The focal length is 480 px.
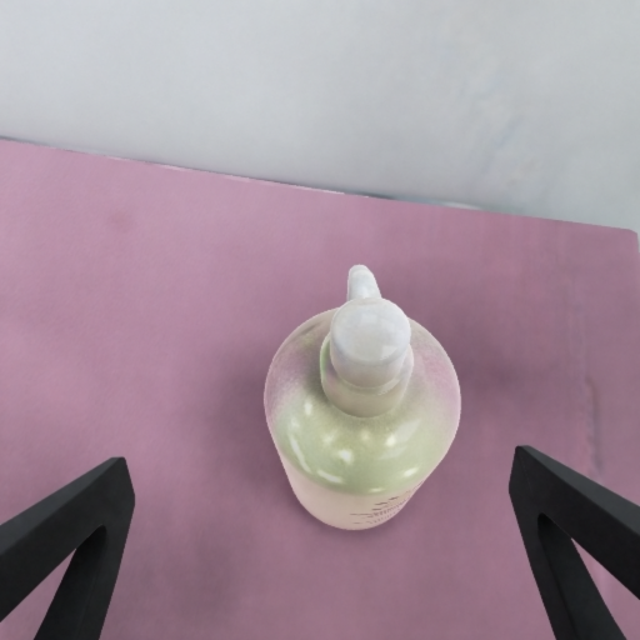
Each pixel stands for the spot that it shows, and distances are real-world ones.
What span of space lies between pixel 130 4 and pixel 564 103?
0.295 m

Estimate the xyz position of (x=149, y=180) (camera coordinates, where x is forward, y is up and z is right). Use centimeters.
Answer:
(42.6, 12.4, -15.1)

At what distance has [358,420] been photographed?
0.572 ft

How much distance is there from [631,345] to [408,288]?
15.9 centimetres

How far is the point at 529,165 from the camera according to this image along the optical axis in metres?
0.360

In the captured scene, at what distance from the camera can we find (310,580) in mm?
270

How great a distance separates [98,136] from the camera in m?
0.441

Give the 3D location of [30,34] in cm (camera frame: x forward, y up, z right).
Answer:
(36.3, 21.5, -21.8)

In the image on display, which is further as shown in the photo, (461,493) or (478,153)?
(478,153)

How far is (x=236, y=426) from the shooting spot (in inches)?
12.38

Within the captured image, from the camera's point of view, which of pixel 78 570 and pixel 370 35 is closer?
pixel 78 570

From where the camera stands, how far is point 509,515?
0.932 ft

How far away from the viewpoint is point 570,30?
0.276m

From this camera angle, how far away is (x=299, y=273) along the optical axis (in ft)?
1.222

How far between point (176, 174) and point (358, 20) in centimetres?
20.8

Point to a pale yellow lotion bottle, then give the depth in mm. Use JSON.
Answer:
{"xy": [364, 418], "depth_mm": 175}

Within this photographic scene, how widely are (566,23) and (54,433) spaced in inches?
15.72
